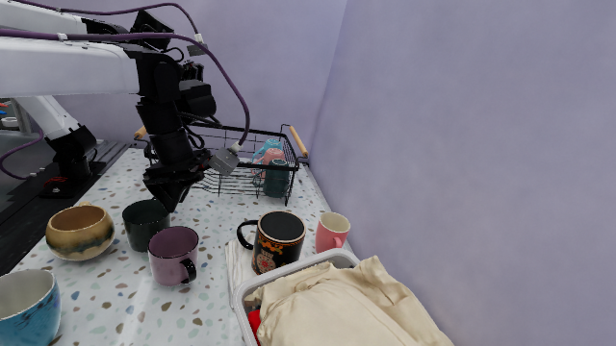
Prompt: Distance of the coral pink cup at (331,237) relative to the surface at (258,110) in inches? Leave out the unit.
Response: 25.8

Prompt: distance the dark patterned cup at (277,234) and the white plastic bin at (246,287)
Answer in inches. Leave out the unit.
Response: 4.4

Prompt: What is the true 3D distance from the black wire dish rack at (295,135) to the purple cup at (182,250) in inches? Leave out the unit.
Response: 20.1

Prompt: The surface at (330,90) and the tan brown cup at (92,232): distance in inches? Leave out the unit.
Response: 33.4

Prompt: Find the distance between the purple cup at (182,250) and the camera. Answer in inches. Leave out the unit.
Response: 21.4

